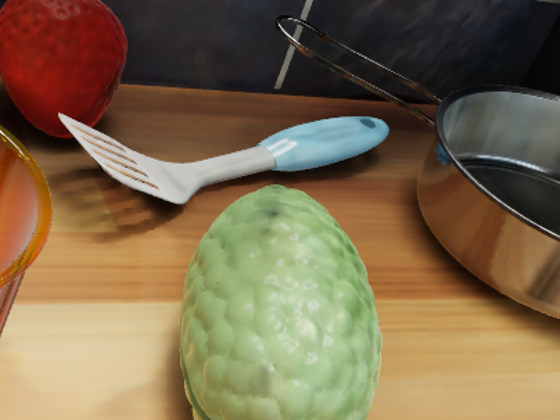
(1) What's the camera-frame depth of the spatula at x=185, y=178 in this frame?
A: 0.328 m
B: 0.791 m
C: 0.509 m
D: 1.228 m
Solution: A
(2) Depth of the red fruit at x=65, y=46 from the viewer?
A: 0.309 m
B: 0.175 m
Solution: A
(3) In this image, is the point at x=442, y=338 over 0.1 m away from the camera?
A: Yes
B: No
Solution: A
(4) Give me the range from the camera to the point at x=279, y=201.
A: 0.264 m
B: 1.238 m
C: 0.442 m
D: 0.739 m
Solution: A
